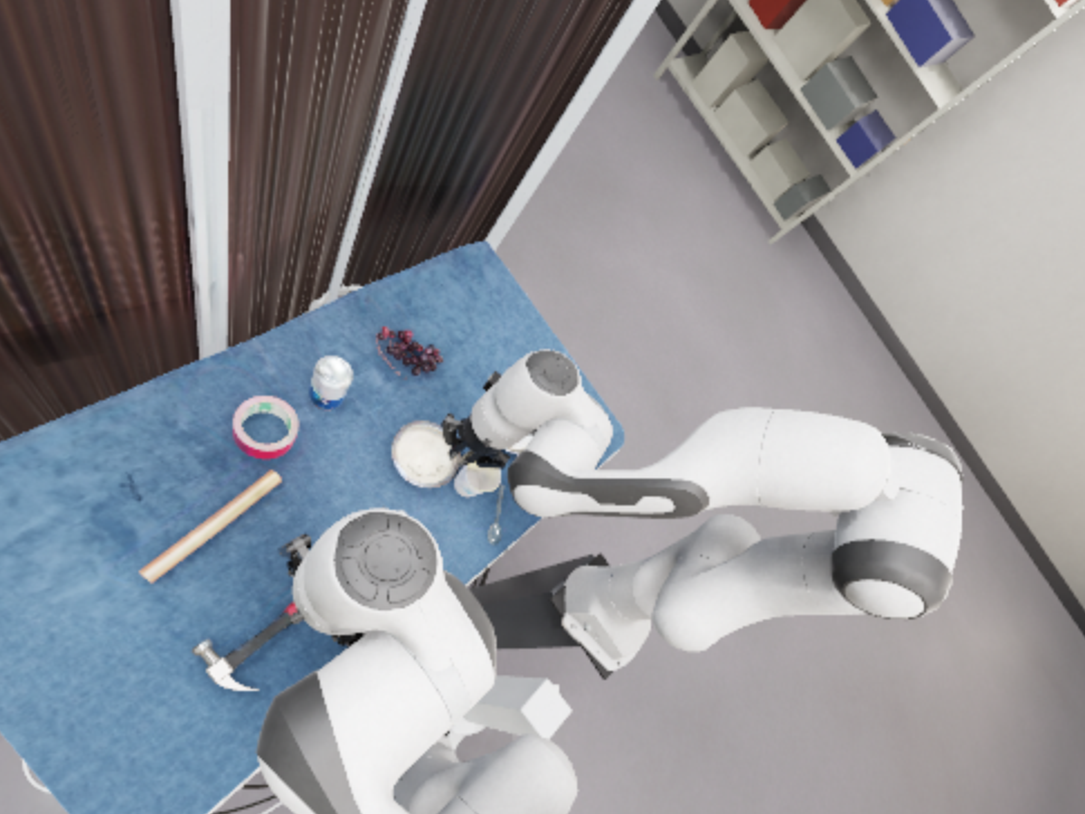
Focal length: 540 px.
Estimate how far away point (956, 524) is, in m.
0.548
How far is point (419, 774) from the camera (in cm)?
74.0
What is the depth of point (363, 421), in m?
1.045
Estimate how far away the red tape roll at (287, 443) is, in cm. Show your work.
Real span ≈ 10.7 cm
Edge pixels: (265, 395), (265, 457)
Span in the image = 457 − 395 = 62 px
Depth = focal length × real span / span in the image = 540 × 10.7 / 62 = 93.2 cm
